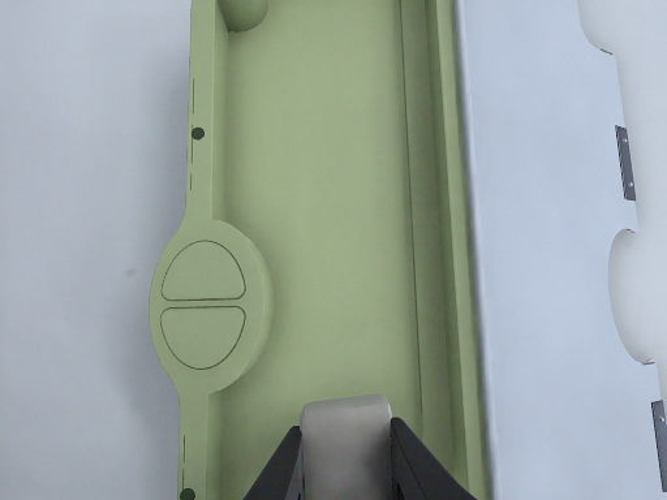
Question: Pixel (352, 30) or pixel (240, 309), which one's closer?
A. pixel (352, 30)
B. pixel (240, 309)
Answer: B

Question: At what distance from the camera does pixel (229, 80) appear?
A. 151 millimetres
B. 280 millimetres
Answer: A

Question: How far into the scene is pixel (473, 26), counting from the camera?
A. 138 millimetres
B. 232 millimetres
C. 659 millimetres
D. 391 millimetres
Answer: A

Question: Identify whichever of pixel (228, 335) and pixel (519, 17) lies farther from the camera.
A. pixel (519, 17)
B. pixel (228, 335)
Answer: A

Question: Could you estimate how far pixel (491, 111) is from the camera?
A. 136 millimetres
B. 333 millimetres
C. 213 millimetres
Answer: A

